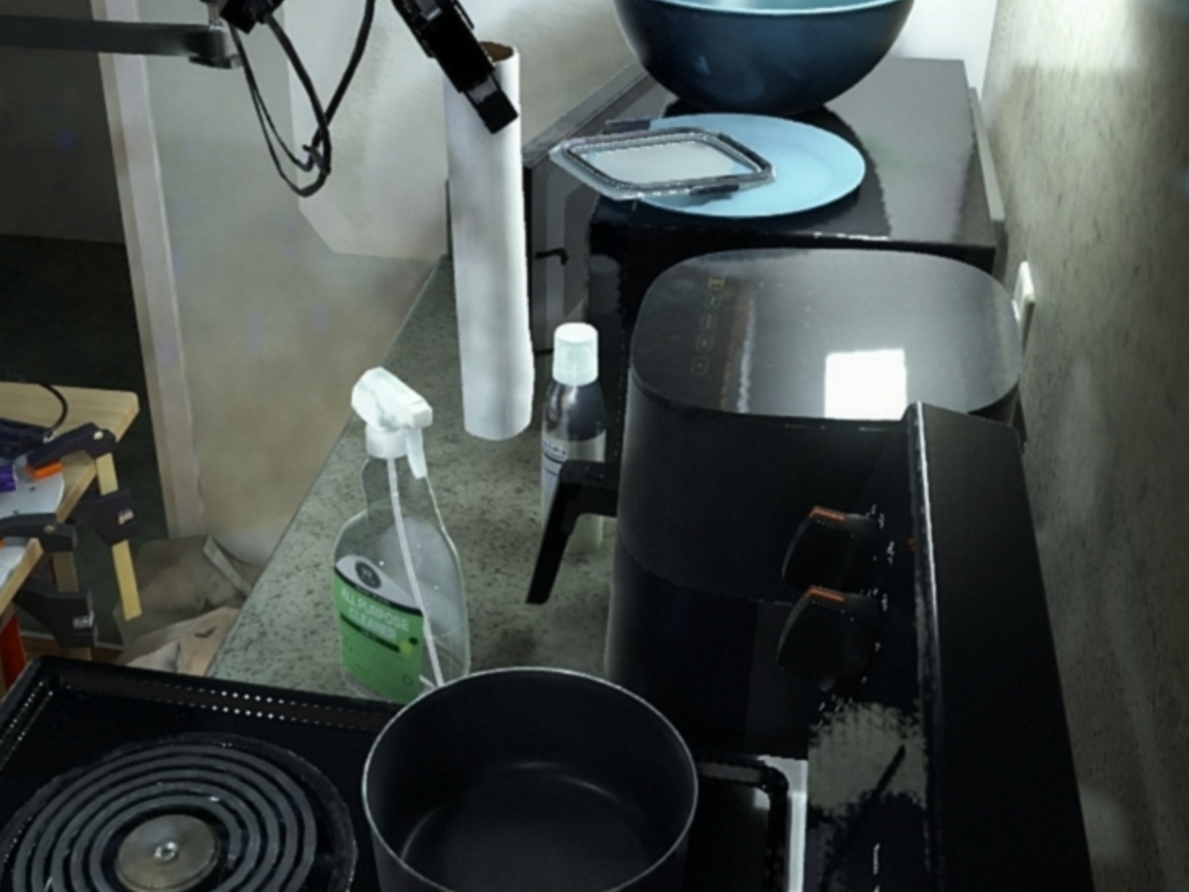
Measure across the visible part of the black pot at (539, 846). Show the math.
Physical size: about 17.6 cm
Opposite edges: (377, 869), (689, 838)
Size in pixels = sqrt((689 - 377)^2 + (869 - 838)^2) = 314 px
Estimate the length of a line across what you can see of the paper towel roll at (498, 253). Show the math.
Physical size: about 4.9 cm
Opposite edges: (453, 256), (525, 252)
Size in pixels = sqrt((525 - 453)^2 + (256 - 252)^2) = 72 px
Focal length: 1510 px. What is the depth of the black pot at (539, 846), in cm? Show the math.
Distance = focal length * physical size / size in pixels = 1510 * 17.6 / 314 = 84.6 cm
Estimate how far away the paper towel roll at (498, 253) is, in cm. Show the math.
Distance = focal length * physical size / size in pixels = 1510 * 4.9 / 72 = 102.8 cm
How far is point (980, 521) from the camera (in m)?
0.759
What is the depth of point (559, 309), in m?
1.472
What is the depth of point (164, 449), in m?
2.127
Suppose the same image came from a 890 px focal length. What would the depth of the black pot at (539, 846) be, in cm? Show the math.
Distance = focal length * physical size / size in pixels = 890 * 17.6 / 314 = 49.9 cm
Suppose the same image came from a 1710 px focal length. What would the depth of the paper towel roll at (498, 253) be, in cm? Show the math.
Distance = focal length * physical size / size in pixels = 1710 * 4.9 / 72 = 116.4 cm
